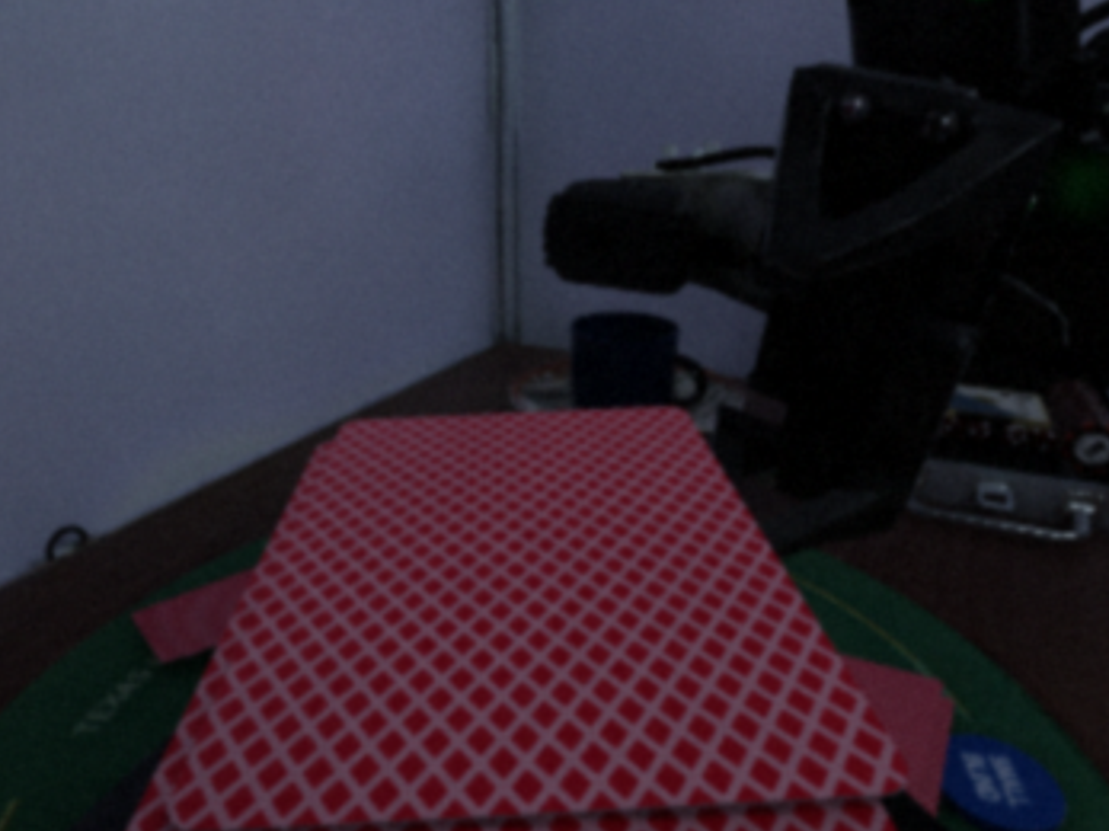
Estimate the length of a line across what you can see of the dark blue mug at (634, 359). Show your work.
True span ≈ 9.8 cm
Edge pixels: (568, 359), (693, 359)
Span in pixels = 693 - 568 = 125 px
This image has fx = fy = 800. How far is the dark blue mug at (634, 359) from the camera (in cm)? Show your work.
Distance from the camera = focal length · true span / span in pixels = 800 · 9.8 / 125 = 62.7 cm
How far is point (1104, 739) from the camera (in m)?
0.360
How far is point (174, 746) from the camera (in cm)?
7.6
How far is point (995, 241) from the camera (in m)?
0.235
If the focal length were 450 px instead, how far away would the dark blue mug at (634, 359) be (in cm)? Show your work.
Distance from the camera = focal length · true span / span in pixels = 450 · 9.8 / 125 = 35.3 cm
